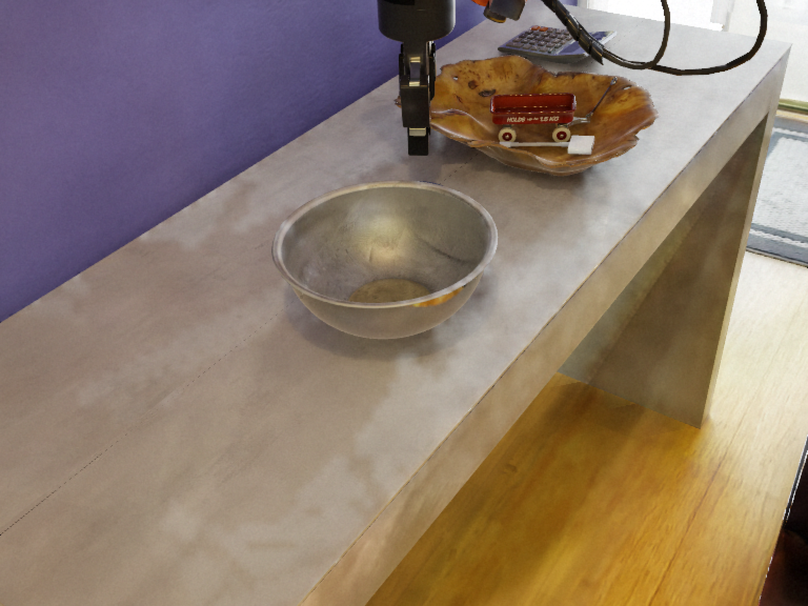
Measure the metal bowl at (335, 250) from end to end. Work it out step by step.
Physical size ~ 18.7 cm
Opposite edges: (272, 259), (491, 259)
Size in the image = 491 - 272 = 219 px
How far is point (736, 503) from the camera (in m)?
1.549
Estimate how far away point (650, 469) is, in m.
1.621
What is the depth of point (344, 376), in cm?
75.2
